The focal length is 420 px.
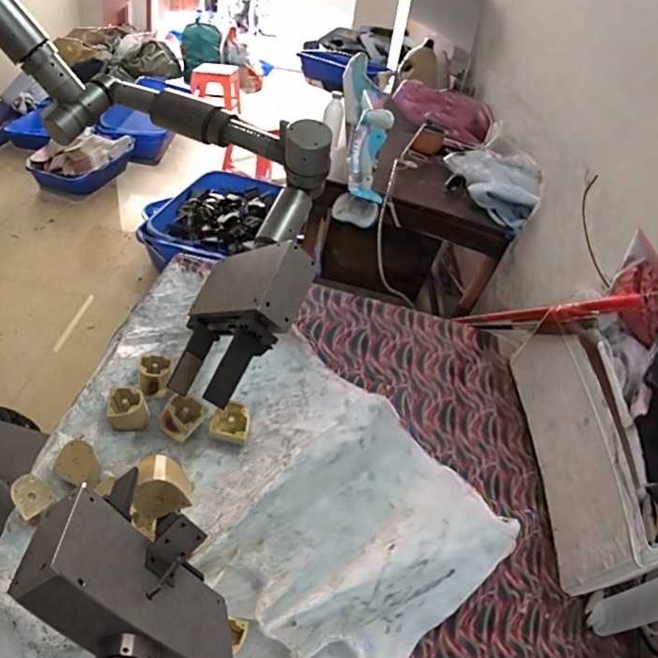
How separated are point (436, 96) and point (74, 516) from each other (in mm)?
1779

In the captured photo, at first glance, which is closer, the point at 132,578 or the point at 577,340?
the point at 132,578

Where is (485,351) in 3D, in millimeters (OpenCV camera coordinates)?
(299, 40, 763)

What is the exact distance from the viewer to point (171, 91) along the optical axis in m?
0.483

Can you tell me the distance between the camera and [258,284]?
401mm

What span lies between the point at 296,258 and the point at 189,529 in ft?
0.881

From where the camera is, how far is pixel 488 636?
413mm

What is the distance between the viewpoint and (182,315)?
2.086 feet

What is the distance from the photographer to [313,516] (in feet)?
1.561

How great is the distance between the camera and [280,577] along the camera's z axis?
1.325ft

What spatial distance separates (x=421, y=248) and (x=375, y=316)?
107.8 centimetres

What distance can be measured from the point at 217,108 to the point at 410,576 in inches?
24.56

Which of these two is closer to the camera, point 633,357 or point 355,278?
point 633,357

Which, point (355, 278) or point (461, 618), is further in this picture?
point (355, 278)

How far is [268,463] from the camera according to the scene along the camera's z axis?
0.492m

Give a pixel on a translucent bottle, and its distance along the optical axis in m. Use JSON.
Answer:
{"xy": [601, 619], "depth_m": 0.422}

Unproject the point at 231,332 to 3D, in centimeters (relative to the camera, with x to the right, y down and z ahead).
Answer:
(-10.9, 0.4, 46.0)

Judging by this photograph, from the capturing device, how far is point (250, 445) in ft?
1.693
